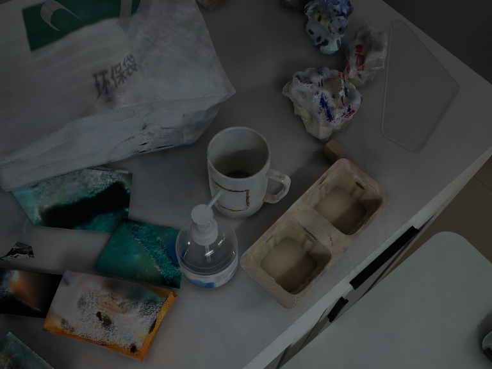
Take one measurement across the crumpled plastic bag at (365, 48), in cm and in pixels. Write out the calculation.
Actual span ≈ 10.1 cm
Opposite edges: (359, 89), (370, 25)
Apparent span = √((370 - 359)² + (89 - 25)²) = 65 px
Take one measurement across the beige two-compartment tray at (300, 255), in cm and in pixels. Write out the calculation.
Actual span ≈ 9.2 cm
Opposite edges: (290, 206), (341, 255)
Apparent span = √((341 - 290)² + (255 - 206)²) = 71 px
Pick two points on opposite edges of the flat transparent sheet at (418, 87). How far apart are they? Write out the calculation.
Actual span ≈ 11.9 cm
Opposite edges: (384, 84), (459, 91)
Apparent span = √((459 - 384)² + (91 - 84)²) = 75 px
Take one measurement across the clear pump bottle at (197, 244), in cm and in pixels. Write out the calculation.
Actual span ≈ 7.6 cm
Opposite edges: (175, 251), (235, 233)
Apparent span = √((235 - 175)² + (251 - 233)²) = 63 px
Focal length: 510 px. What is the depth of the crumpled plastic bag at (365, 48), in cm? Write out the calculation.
Depth = focal length × actual span / apparent span = 510 × 10.1 / 65 = 79.2 cm
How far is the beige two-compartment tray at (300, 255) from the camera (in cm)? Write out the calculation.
Depth = focal length × actual span / apparent span = 510 × 9.2 / 71 = 66.1 cm
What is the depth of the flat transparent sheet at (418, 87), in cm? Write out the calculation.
Depth = focal length × actual span / apparent span = 510 × 11.9 / 75 = 80.9 cm
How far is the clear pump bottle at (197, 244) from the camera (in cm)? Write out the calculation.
Depth = focal length × actual span / apparent span = 510 × 7.6 / 63 = 61.5 cm
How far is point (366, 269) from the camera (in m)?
0.808
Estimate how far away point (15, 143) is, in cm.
55.3
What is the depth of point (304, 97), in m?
0.760
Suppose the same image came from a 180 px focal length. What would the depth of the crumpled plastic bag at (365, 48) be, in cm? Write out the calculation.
Depth = focal length × actual span / apparent span = 180 × 10.1 / 65 = 28.0 cm
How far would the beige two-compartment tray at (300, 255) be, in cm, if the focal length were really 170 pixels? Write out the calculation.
Depth = focal length × actual span / apparent span = 170 × 9.2 / 71 = 22.0 cm
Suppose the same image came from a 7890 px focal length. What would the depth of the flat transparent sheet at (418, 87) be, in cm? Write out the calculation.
Depth = focal length × actual span / apparent span = 7890 × 11.9 / 75 = 1251.9 cm
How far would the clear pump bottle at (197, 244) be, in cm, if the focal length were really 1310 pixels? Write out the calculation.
Depth = focal length × actual span / apparent span = 1310 × 7.6 / 63 = 158.0 cm
